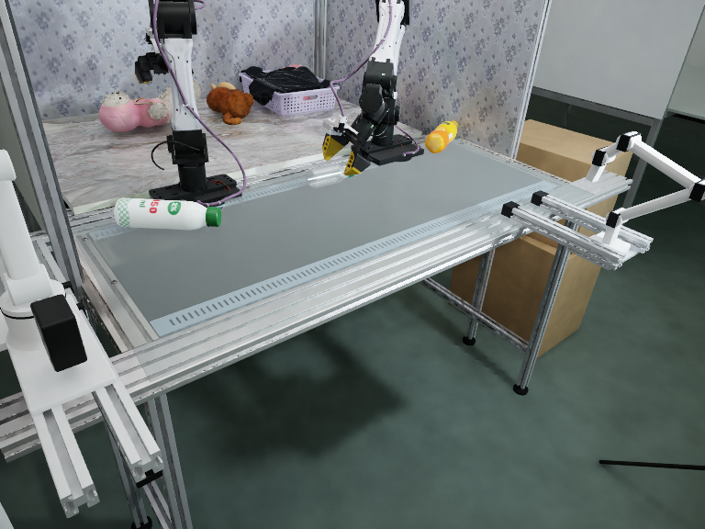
- From the camera's viewpoint, is the white bottle at x=149, y=212 closer in than the lilac laundry basket at x=325, y=91?
- yes
- Give me the depth of the orange brown plush toy at x=226, y=95.
- around 178 centimetres
- Tell me how far into the scene the clear plastic bottle at x=318, y=175 sits, measured from the camera.
- around 132 centimetres
- How far from the lilac laundry basket at x=325, y=91 is the orange juice bottle at x=431, y=141?
- around 53 centimetres
- What's the as-the-crow-flies distance from the orange brown plush toy at x=226, y=95 to the spot at x=640, y=237?
- around 134 centimetres
- Work out how far the orange juice bottle at x=431, y=141 is from the camera's viewpoint.
- around 158 centimetres
- Which is closer to where the photo was taken from, the spot at x=385, y=70 or the spot at x=52, y=133?
- the spot at x=385, y=70
- Work out how far the spot at x=408, y=14 is from the camera's viewpoint.
- around 140 centimetres
